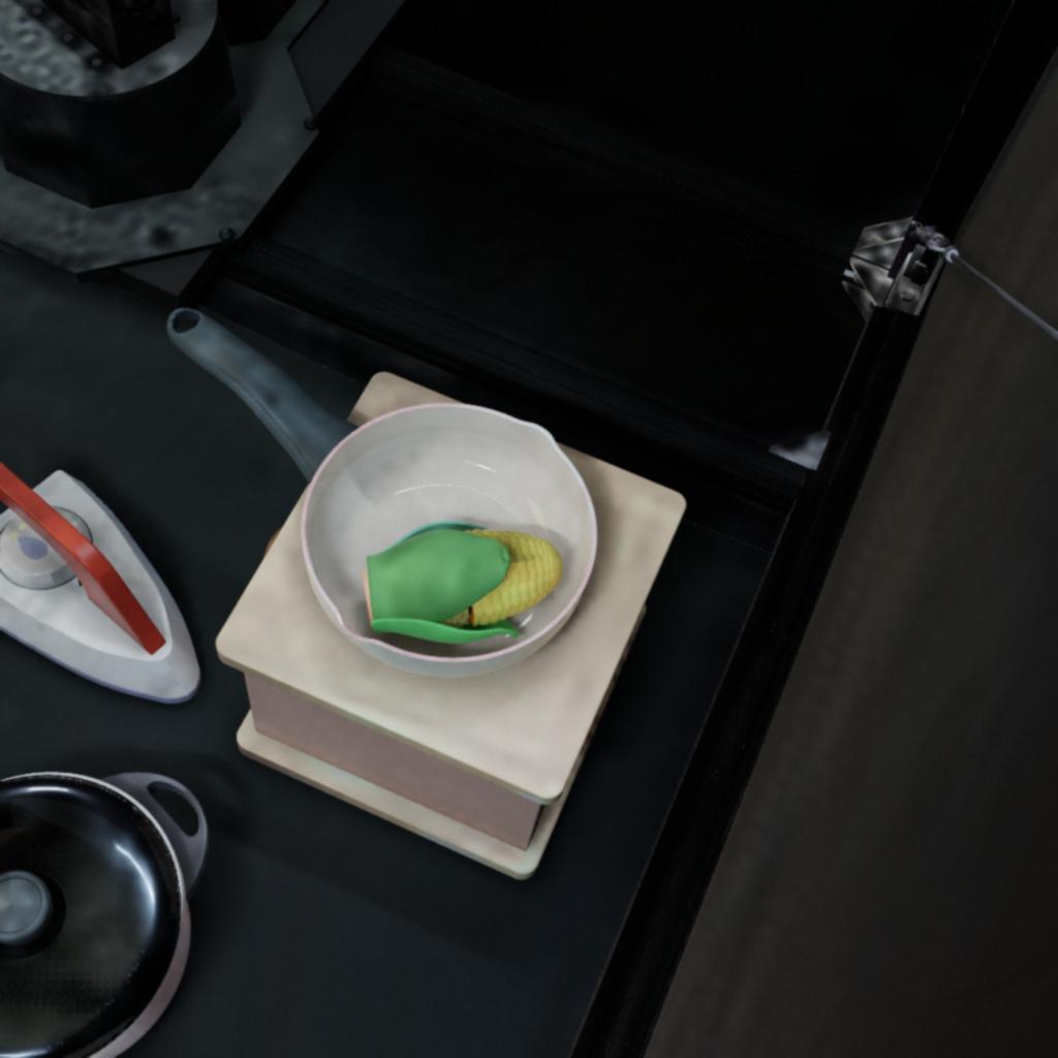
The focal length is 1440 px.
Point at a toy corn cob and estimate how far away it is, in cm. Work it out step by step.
Location: (460, 579)
Edges: (363, 569), (546, 595)
Size in the image = √((546 − 363)² + (595 − 569)²) = 185 px
Real size ≈ 7.1 cm
Depth = focal length × real size / size in the image = 1440 × 7.1 / 185 = 55.3 cm
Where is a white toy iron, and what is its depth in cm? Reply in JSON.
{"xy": [86, 561], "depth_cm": 61.6}
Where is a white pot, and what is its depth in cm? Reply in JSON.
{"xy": [180, 842], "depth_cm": 58.6}
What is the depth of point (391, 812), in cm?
63.9
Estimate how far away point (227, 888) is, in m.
0.628
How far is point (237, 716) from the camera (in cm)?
66.6
